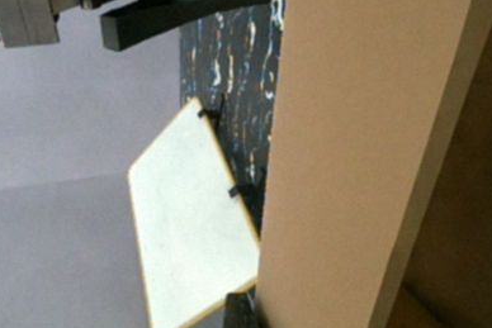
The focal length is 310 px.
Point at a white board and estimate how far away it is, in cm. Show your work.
Pixel: (190, 186)
Opposite edges: (179, 111), (210, 313)
Size in the image = √((210 − 179)² + (313 − 111)²) = 204 px
True size ≈ 30.0 cm
Depth = focal length × true size / size in the image = 310 × 30.0 / 204 = 45.6 cm
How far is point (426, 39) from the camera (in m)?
0.019
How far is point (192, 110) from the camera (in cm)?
50.4
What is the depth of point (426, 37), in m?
0.019
